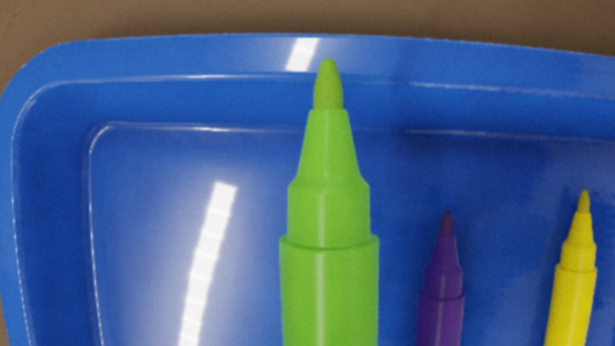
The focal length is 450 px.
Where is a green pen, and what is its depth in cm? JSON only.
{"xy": [319, 332], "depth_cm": 6.0}
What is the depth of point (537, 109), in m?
0.129
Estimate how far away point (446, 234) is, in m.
0.137
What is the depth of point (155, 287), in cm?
14.7
